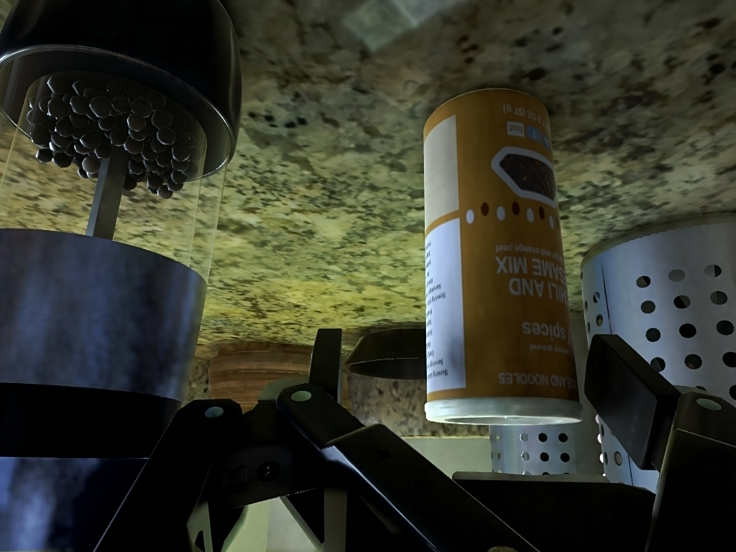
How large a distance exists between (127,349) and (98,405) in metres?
0.012

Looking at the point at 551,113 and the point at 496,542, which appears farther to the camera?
the point at 551,113

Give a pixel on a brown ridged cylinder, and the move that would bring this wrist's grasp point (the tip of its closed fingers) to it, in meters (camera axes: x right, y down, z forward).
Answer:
(242, 366), offset (-0.177, 0.083, 0.426)

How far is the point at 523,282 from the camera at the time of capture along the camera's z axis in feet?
0.498

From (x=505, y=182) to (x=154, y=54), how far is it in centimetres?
10.6

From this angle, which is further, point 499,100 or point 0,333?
point 499,100

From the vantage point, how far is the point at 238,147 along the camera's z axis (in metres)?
0.216

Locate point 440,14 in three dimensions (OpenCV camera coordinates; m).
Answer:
(0.021, -0.076, 0.148)

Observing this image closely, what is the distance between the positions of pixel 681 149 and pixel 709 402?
13.5cm

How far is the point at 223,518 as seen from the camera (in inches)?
4.28

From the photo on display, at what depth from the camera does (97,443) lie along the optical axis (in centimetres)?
9.8

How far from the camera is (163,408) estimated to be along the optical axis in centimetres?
11.1

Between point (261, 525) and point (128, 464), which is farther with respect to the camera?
point (261, 525)

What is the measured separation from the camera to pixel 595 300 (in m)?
0.316

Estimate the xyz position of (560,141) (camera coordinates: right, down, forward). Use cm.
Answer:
(7.8, -5.4, 20.7)

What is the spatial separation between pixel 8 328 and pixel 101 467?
3.1 centimetres

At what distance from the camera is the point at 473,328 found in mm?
150

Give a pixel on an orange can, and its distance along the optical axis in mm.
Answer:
(469, 212), 162 mm

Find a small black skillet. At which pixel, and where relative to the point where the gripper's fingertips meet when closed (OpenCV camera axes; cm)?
[367,356], offset (-3.1, 5.8, 34.1)

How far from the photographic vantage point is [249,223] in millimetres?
289
